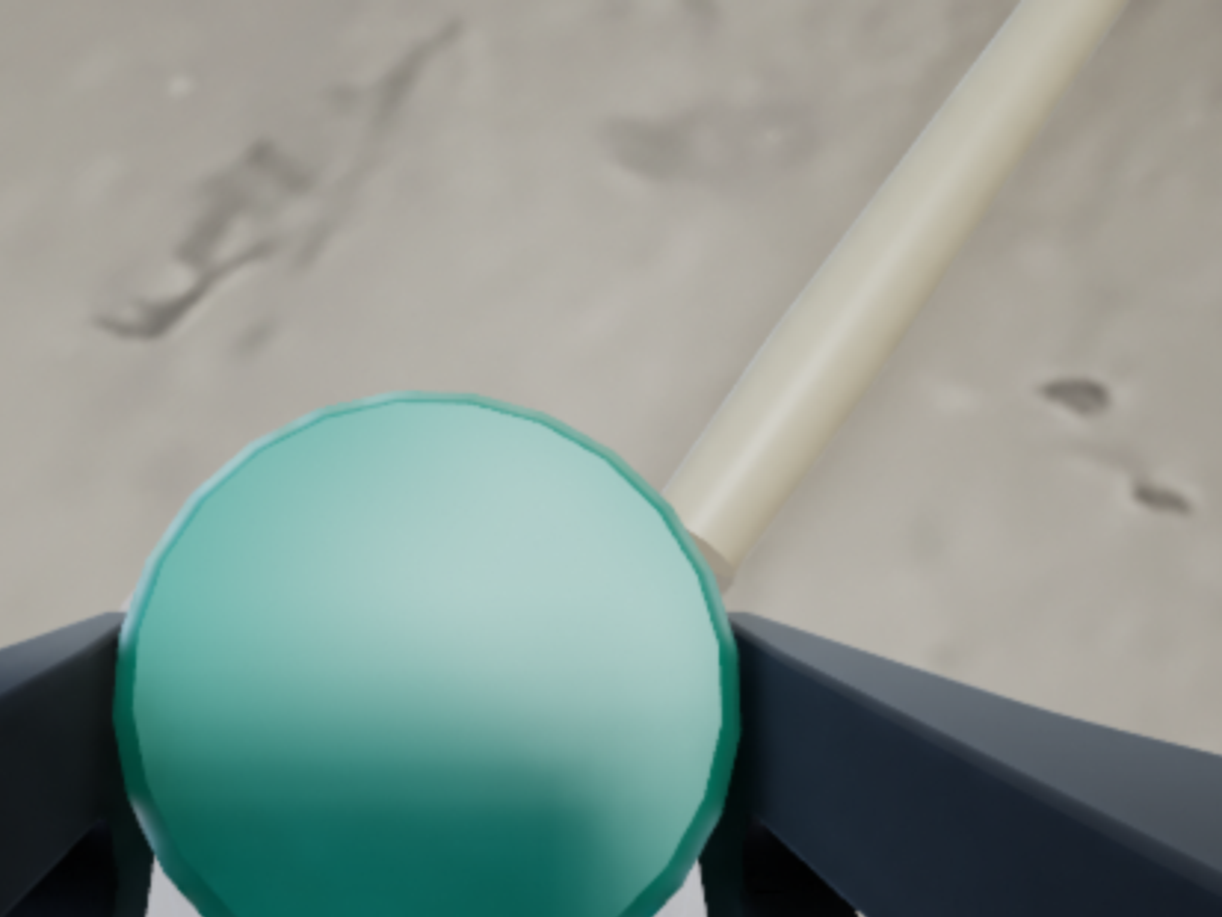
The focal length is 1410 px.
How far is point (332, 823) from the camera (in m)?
0.074
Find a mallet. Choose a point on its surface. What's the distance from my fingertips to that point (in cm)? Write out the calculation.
Where the fingertips would meet: pixel (426, 698), depth ≈ 9.3 cm
Mallet: pixel (951, 152), depth ≈ 32.2 cm
Forward = object depth - fingertip depth = 32.2 - 9.3 = 22.9 cm
Right of the fingertips ≈ 12.2 cm
Down from the fingertips ≈ -9.8 cm
Straight-line distance = √(forward² + right² + down²) = √(22.9² + 12.2² + (-9.8)²) = 27.7 cm
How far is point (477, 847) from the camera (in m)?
0.074
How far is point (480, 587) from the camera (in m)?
0.078
